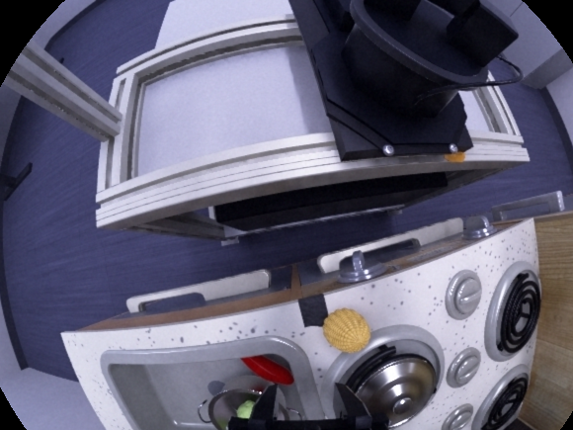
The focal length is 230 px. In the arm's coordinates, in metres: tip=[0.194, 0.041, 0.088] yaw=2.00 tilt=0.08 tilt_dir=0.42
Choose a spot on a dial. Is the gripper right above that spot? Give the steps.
Dial: pixel (466, 290)
Where the gripper would land: (304, 375)
Error right in the picture ≈ 0.165 m
Error up in the picture ≈ 0.074 m
Picture right, in the arm's axes = (cos(yaw), sin(yaw)) = (cos(2.00), sin(2.00)) = (-0.416, 0.909)
Picture up, in the arm's axes = (-sin(yaw), cos(yaw)) = (-0.909, -0.416)
Move = error right × picture right + error up × picture up = 0.165 × (-0.416, 0.909) + 0.074 × (-0.909, -0.416) = (-0.136, 0.119) m
Target = tip + move = (0.194, 0.041) + (-0.136, 0.119) = (0.058, 0.160) m
Length of the move = √((-0.136)² + 0.119²) = 0.181 m
Lined up (within 0.02 m)? 0.181 ≥ 0.02, so no
